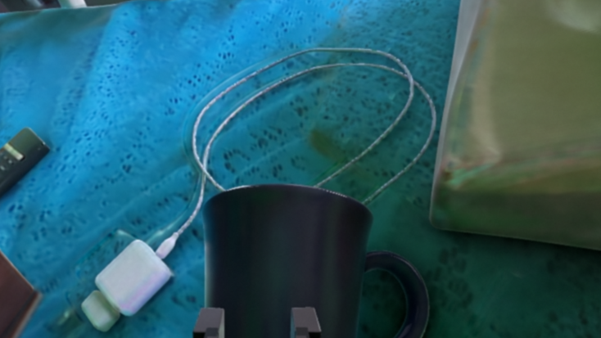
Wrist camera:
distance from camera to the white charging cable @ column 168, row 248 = 310 millimetres.
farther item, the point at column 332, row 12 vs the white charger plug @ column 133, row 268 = The point at column 332, row 12.
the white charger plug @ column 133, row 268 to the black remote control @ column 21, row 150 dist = 202 millimetres.
